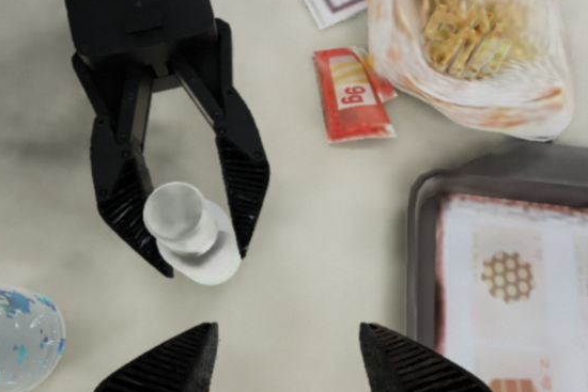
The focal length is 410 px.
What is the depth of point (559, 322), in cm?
27.5
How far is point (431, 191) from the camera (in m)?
0.303
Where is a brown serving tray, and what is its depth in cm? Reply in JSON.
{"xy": [544, 173], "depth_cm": 29.2}
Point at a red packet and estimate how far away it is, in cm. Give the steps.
Location: (341, 67)
Endpoints: (319, 99), (394, 89)
Size in the image = sqrt((394 - 319)**2 + (99 - 89)**2) = 76 px
Real size ~ 6.0 cm
Distance from the camera = focal length * real size / size in the image = 410 * 6.0 / 76 = 32.4 cm
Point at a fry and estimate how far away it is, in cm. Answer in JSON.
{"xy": [481, 13], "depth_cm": 30.9}
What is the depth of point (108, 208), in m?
0.225
